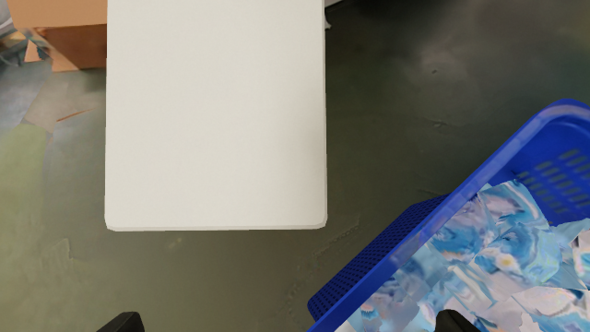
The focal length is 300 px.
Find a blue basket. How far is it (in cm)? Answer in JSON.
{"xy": [558, 160], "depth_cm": 60.1}
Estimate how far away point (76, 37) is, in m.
1.250
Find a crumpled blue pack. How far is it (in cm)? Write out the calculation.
Pixel: (514, 261)
Edge pixels: (494, 282), (551, 235)
Size in pixels = sqrt((551 - 494)**2 + (282 - 235)**2) = 74 px
Physical size ~ 13.9 cm
Distance = focal length * physical size / size in pixels = 300 * 13.9 / 74 = 56.4 cm
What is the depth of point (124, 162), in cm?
11.4
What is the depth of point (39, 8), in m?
1.213
